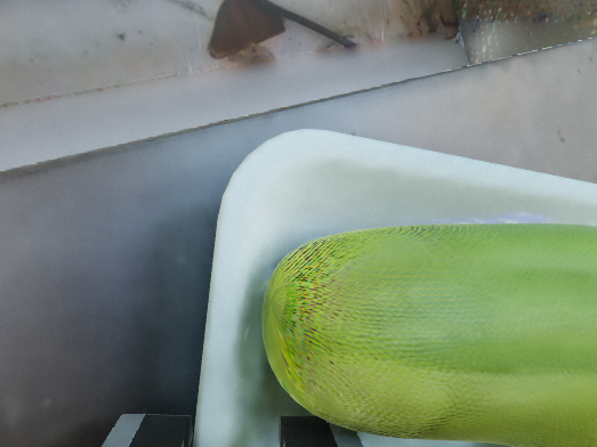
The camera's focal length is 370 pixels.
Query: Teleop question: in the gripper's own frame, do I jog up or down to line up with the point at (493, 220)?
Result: Go up.
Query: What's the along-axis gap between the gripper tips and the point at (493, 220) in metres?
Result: Around 0.028 m to go.
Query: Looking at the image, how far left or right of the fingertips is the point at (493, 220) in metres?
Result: Roughly 0.076 m right for the point at (493, 220).
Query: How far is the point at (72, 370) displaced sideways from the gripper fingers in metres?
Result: For the point at (72, 370): 0.040 m left.
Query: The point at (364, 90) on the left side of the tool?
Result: Nope
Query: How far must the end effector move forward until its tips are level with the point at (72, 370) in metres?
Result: Estimated 0.008 m.
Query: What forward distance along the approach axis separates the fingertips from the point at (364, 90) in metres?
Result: Around 0.042 m forward.
